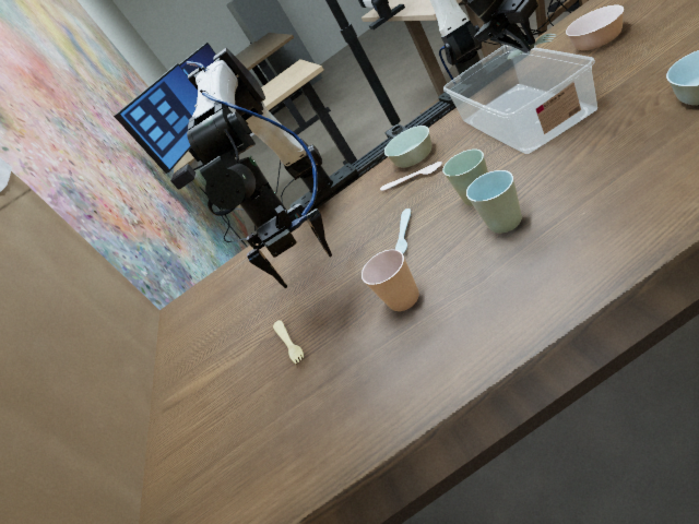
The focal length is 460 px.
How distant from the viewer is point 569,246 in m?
0.67

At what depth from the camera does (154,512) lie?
728 millimetres

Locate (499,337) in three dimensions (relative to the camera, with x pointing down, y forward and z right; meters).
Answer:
(0.103, 0.622, 0.204)

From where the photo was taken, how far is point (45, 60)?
5.891 ft

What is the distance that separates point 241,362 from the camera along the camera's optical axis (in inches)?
35.14

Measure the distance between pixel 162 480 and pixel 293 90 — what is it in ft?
7.10

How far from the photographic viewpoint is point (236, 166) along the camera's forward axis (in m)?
0.65

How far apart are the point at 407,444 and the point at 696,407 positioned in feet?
3.12

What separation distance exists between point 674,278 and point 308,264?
0.68 m

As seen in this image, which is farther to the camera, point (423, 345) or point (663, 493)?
point (663, 493)

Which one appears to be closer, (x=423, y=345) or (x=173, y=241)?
(x=423, y=345)

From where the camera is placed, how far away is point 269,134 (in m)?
1.00

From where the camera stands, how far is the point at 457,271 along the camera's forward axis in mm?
760

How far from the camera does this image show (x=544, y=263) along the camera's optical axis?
0.67 meters

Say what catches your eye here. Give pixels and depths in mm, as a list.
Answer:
- pink cup (391, 266): 773 mm
- pink bowl (606, 21): 1071 mm
- pale green bowl (411, 145): 1162 mm
- clear plastic container (531, 96): 1036 mm
- yellow fork (283, 334): 870 mm

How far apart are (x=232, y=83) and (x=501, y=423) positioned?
708mm

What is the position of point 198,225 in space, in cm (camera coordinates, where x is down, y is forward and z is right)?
(-18.0, 225.8, -74.6)

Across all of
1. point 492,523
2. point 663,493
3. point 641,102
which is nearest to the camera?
point 641,102
